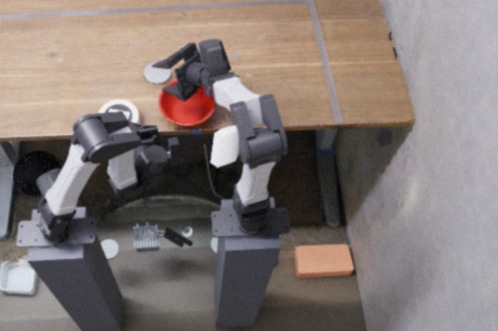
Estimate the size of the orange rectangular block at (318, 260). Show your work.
Physical size: about 22.3 cm
Edge pixels: (294, 261), (351, 259)
Size in the image = sqrt((351 - 294)^2 + (261 - 259)^2) = 57 px
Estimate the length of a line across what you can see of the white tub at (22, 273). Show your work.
Physical size: about 14.4 cm
Edge pixels: (0, 275), (37, 276)
Size in the image = sqrt((37 - 0)^2 + (276 - 275)^2) = 37 px
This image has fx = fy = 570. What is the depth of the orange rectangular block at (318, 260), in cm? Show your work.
Distance = focal length * physical size / size in the image = 570 * 22.3 / 57 = 223.0 cm
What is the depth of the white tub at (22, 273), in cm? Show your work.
Distance = focal length * physical size / size in the image = 570 * 14.4 / 37 = 221.8 cm
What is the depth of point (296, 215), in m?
2.41
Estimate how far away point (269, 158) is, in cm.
118.9
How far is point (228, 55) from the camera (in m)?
1.77
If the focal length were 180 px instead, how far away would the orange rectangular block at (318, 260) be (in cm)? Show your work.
Distance = focal length * physical size / size in the image = 180 * 22.3 / 57 = 70.4 cm
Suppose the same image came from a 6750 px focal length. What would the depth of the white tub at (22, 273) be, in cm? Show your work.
Distance = focal length * physical size / size in the image = 6750 * 14.4 / 37 = 2627.0 cm
